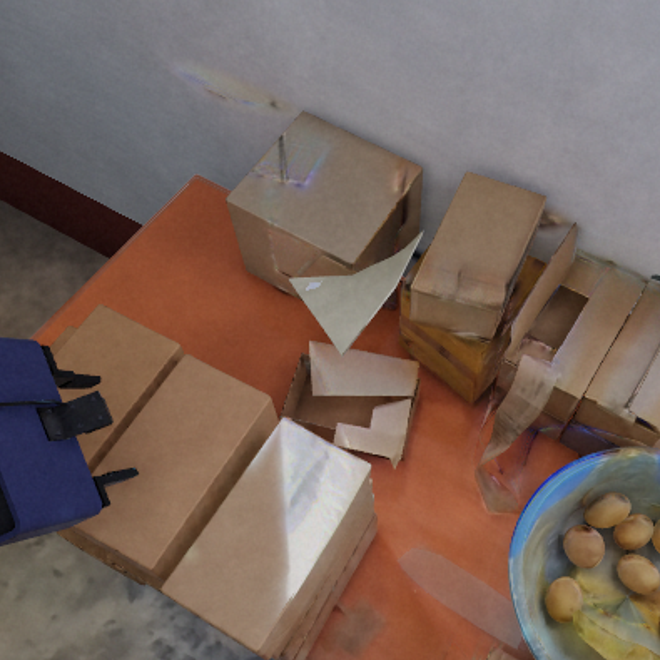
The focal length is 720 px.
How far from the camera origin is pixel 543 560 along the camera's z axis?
2.920ft

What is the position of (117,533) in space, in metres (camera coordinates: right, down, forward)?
(-0.198, 0.194, 0.686)

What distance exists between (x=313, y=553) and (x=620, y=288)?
576mm

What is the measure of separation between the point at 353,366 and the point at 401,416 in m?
0.10

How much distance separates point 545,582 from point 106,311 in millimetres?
627

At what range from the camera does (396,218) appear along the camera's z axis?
1055 mm

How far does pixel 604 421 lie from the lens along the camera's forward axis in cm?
89.0

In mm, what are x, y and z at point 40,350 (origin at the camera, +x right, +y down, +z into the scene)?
(-225, 19, 602)

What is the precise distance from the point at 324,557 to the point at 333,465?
90 millimetres

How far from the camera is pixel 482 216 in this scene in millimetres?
945

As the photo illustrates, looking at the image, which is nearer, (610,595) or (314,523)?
(314,523)

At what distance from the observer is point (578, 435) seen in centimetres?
94.5

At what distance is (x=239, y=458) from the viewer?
0.74 meters

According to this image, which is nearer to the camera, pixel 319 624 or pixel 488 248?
pixel 319 624

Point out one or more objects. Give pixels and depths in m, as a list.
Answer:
- packed carton [318,492]: 0.691 m
- brown cardboard box [351,191]: 1.049 m

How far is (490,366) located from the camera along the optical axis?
99.4cm

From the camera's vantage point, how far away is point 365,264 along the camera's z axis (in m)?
1.02

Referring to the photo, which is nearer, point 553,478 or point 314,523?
point 314,523
